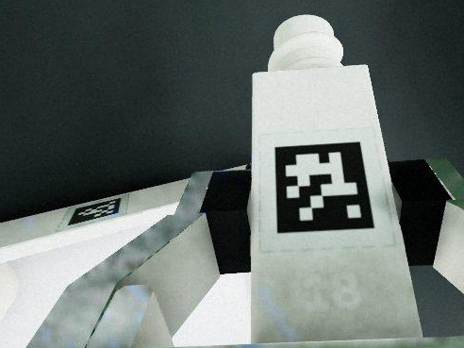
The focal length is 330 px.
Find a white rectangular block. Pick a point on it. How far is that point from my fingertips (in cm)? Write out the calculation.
Where the fingertips would meet: at (317, 187), depth: about 8.3 cm
White rectangular block: at (314, 241), depth: about 6.4 cm
Forward = object depth - fingertip depth = 6.4 - 8.3 = -1.9 cm
Right of the fingertips: about -0.2 cm
Down from the fingertips: about 0.8 cm
Distance = sqrt(forward^2 + right^2 + down^2) = sqrt((-1.9)^2 + (-0.2)^2 + 0.8^2) = 2.1 cm
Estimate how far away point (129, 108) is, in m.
0.162
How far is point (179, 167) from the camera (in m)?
0.176
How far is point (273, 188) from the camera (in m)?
0.070
